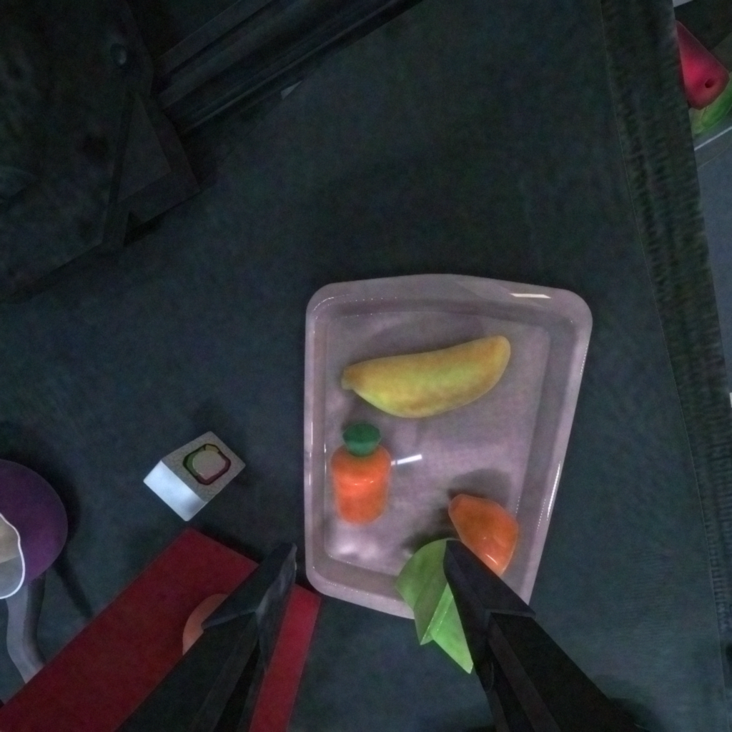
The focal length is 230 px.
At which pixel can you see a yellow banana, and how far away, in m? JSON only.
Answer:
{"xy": [372, 381], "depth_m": 0.113}

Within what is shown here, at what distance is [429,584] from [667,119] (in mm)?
265

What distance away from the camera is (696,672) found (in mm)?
151

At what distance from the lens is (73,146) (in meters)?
0.108

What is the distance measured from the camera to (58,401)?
179 mm

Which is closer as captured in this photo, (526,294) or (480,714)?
(526,294)

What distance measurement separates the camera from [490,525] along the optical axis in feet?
0.397

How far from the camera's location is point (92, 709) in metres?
0.097

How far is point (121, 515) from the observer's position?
19.3 cm

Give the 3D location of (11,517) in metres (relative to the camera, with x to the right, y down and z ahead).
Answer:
(-0.256, 0.110, 0.163)

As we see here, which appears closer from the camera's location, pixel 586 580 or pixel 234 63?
pixel 234 63

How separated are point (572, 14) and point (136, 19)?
0.224 metres

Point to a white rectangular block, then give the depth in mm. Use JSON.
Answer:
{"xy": [192, 479], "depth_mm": 135}

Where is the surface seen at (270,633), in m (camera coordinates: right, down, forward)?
(-0.029, 0.082, 0.069)

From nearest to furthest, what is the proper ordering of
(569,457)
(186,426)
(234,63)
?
(234,63), (569,457), (186,426)

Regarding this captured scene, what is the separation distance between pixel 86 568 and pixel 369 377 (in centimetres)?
33.6

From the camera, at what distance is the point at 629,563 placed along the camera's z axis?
0.144 meters

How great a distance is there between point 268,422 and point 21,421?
22.2 centimetres

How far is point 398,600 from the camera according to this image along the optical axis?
0.510 feet
